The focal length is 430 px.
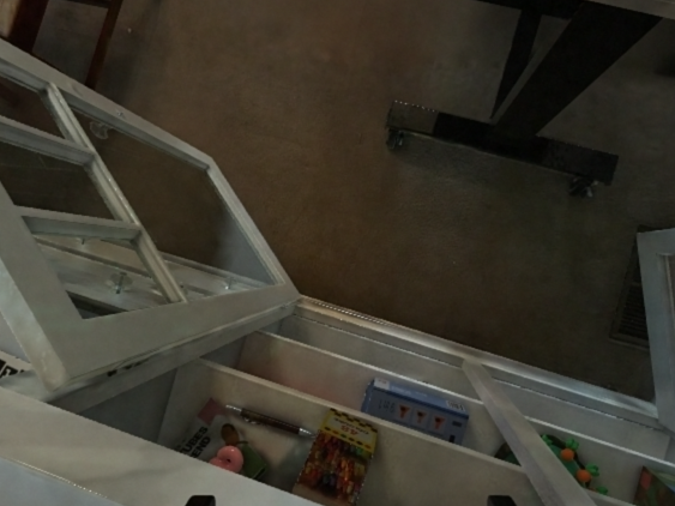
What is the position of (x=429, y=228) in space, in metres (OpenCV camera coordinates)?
(0.281, -0.073, 1.281)

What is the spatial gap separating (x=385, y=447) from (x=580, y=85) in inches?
27.01

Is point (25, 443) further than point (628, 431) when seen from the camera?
No

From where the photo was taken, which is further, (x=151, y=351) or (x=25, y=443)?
(x=151, y=351)

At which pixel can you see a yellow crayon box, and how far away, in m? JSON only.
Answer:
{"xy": [337, 452], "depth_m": 0.526}

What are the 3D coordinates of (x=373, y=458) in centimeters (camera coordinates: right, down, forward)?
(5.2, 29.4, 60.3)

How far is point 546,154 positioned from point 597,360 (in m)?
0.609

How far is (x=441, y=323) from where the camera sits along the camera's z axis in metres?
1.269

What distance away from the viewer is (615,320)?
1.191 metres

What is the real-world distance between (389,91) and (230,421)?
105.6 cm

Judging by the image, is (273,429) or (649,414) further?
(649,414)

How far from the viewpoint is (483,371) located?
1056 mm

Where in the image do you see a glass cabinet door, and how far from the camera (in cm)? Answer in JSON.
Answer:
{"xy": [61, 198], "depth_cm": 53.8}

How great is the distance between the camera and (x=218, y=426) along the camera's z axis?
628 mm

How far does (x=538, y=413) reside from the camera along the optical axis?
1.120 metres

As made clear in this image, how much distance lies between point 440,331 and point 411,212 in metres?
0.369

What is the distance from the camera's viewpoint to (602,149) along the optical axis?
121.3 centimetres

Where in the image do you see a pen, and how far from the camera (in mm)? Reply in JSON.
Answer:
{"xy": [287, 425], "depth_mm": 612}

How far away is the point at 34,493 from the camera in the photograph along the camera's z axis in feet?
0.813

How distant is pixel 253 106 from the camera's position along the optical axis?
1.378 m
